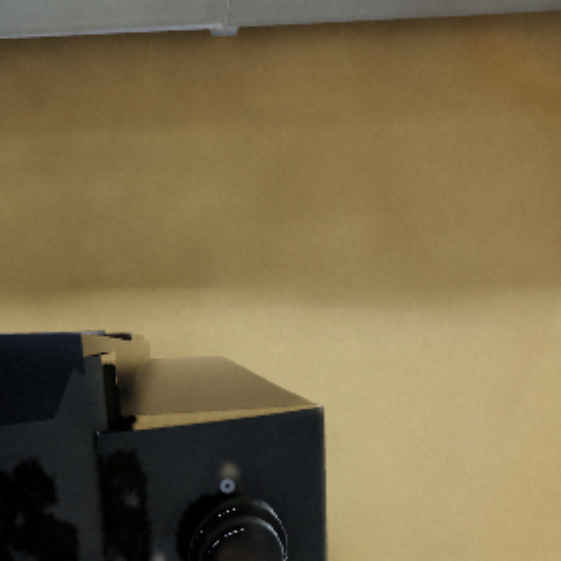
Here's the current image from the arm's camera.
[request] Distance from camera to pixel x=333, y=513: does it exceed 30cm?
[A] Yes
[B] No
[reply] [A]
[request] Kindly provide the distance between pixel x=426, y=15 and pixel x=248, y=84.
[A] 74.9cm
[B] 39.7cm
[C] 141.4cm
[D] 21.0cm
[reply] [D]
[request] In this picture, how far from the camera is pixel x=381, y=402?
[A] 223.7cm
[B] 120.4cm
[C] 415.7cm
[D] 64.8cm
[reply] [D]
[request] So how far away from us is pixel x=404, y=183 in this picture?
[A] 98.7cm
[B] 68.7cm
[reply] [B]
[request] From where this photo was taken, how far away is pixel x=268, y=485?
[A] 7.9cm
[B] 12.9cm
[C] 21.0cm
[D] 4.9cm
[reply] [B]
